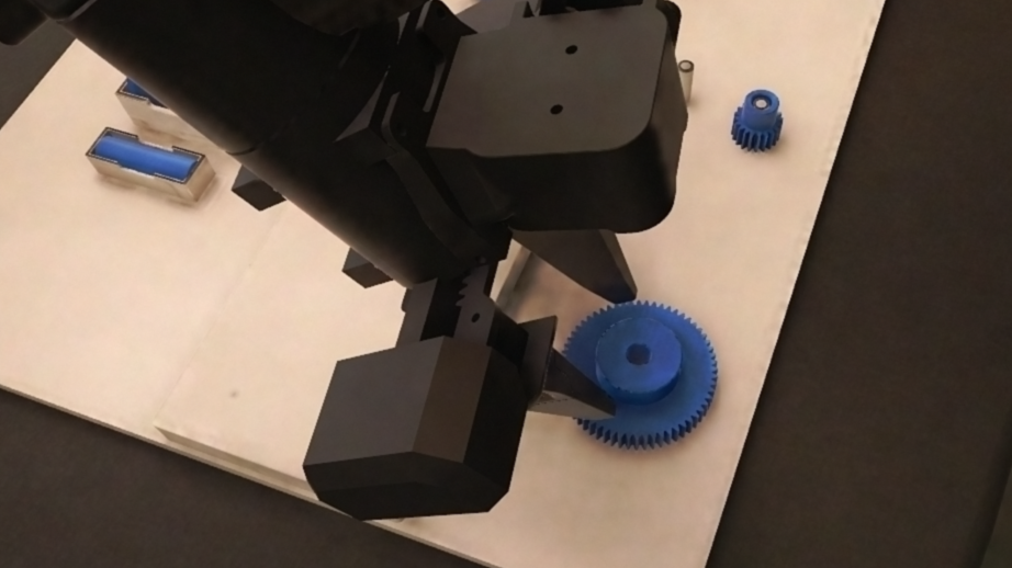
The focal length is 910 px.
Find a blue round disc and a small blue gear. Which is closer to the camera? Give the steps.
Blue round disc: pixel (658, 341), depth ≈ 35.0 cm
Small blue gear: pixel (765, 133), depth ≈ 40.6 cm
Compare the depths: 35.0 < 40.6
Answer: blue round disc
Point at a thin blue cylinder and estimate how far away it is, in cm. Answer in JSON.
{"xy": [149, 157], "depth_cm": 41.2}
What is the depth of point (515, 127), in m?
0.22
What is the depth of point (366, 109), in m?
0.22
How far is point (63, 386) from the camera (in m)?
0.38
